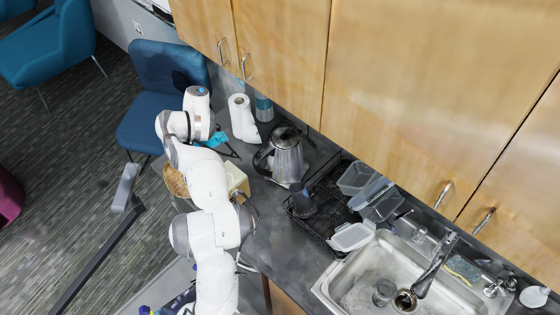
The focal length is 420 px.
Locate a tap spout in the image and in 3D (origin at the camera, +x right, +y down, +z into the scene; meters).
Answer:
(423, 287), at (0.453, 0.411, 1.324)

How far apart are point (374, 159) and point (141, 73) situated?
6.112 ft

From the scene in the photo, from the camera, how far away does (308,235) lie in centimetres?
162.7

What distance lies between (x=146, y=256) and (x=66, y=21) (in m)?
1.675

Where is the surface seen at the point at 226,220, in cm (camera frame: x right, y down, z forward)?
(-13.4, 15.7, 104.9)

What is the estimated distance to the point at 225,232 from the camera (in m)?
1.040

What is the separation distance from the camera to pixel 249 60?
1.311 meters

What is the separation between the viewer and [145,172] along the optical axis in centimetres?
287.0

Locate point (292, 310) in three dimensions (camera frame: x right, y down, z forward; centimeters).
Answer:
(5.4, 64.3, 175.4)

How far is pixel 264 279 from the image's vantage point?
5.653 feet

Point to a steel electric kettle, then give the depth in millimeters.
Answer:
[286, 147], 1595 millimeters

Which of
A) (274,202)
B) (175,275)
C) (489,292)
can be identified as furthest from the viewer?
(175,275)

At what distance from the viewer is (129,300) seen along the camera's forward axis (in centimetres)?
236.4

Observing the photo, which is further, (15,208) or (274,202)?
(15,208)

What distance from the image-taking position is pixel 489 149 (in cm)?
86.5

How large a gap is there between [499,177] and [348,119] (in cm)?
40.6

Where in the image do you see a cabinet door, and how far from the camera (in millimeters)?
[284, 31], 1098 millimeters

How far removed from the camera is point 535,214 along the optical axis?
88.6 centimetres

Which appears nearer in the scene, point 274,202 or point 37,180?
point 274,202

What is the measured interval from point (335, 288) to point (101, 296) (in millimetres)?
1471

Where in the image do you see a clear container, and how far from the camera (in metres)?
(348, 183), 1.673 metres
